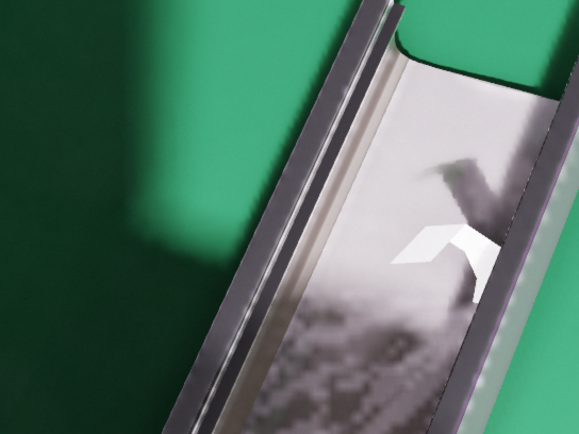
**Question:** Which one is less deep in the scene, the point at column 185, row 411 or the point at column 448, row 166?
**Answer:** The point at column 185, row 411

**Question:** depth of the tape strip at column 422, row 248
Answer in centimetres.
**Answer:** 45.4 cm

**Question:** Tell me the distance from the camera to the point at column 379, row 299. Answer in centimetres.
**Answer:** 49.5 cm

